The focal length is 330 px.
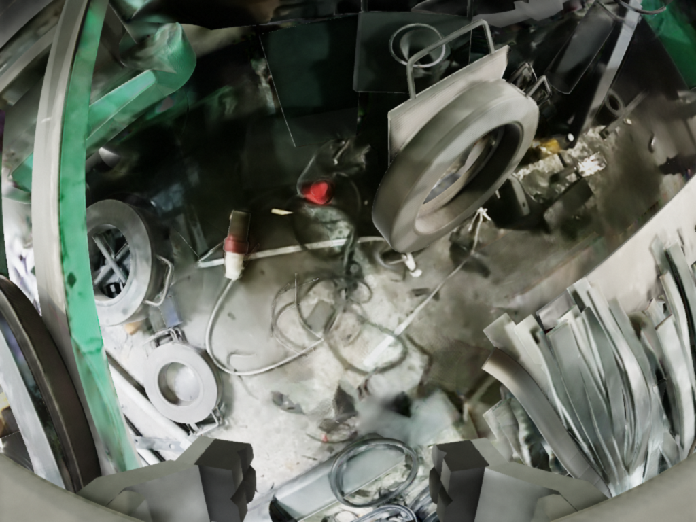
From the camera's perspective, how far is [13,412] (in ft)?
0.52

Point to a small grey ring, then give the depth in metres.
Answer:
[181,393], 0.975 metres

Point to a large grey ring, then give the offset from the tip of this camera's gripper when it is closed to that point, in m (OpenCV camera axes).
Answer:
(408,191), offset (0.113, -0.184, 0.519)

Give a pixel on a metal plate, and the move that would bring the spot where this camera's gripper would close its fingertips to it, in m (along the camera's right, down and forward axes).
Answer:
(447, 89), offset (0.174, -0.353, 0.430)

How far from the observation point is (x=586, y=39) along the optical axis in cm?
65.3

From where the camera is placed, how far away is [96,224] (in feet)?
2.82

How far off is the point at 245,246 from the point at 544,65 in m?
1.33

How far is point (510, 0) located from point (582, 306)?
2.073 feet

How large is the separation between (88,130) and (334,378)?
91.1 cm

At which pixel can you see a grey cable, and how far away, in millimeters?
[249, 373], 977 millimeters

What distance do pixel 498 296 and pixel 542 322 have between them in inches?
29.03

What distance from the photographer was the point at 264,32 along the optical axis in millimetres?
1030

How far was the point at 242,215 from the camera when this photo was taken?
0.95 metres

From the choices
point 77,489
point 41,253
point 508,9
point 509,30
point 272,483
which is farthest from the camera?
point 509,30

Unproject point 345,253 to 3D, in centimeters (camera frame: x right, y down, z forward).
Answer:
(-0.7, -2.3, 98.7)

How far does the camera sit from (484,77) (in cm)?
54.6

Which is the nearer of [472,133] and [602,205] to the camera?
[472,133]

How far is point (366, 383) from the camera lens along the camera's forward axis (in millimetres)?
988

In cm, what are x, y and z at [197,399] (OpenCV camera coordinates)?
(-48.1, 44.2, 92.9)

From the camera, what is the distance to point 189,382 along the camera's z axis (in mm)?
980

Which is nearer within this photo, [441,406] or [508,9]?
[508,9]
